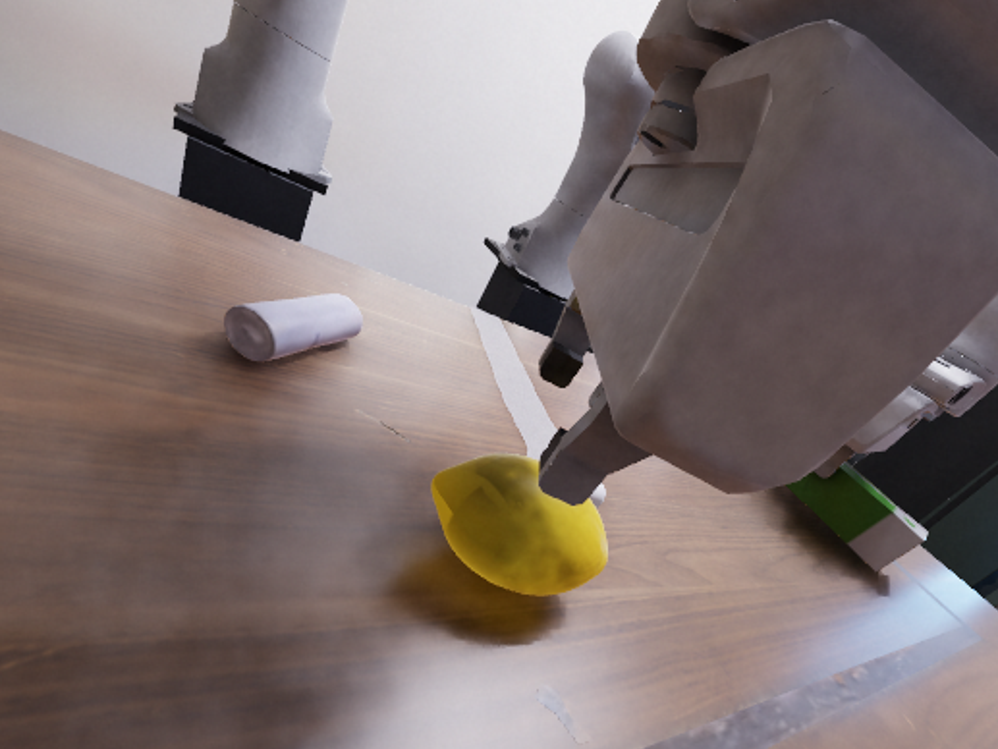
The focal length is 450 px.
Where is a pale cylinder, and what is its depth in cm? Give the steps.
Pixel: (319, 313)
Edges: (227, 335), (362, 318)
Apparent size = √((362 − 227)² + (335 − 318)²) = 136 px
Real size ≈ 8.5 cm
Distance = focal length × real size / apparent size = 450 × 8.5 / 136 = 28.1 cm
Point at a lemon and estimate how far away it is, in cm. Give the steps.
Pixel: (560, 553)
Edges: (496, 453), (547, 594)
Apparent size = √((547 − 496)² + (594 − 453)²) = 150 px
Real size ≈ 6.5 cm
Distance = focal length × real size / apparent size = 450 × 6.5 / 150 = 19.5 cm
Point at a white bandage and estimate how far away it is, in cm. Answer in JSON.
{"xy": [531, 433], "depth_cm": 35.8}
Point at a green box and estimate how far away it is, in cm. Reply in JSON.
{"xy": [850, 500], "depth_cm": 48.7}
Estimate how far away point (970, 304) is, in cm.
7.3
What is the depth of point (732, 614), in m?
0.296
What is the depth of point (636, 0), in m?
1.073
